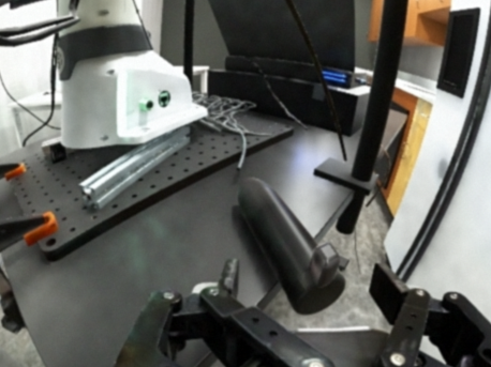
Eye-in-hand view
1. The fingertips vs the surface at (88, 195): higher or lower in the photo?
lower
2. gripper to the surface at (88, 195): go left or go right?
left
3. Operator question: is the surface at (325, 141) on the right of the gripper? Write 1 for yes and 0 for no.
1
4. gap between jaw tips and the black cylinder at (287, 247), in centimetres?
2.2
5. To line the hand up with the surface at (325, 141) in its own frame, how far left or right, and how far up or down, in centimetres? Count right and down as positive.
9.3, -8.9
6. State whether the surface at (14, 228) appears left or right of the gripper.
left
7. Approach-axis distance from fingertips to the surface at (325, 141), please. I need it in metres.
0.351
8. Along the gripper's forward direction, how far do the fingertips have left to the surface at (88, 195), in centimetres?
7.2
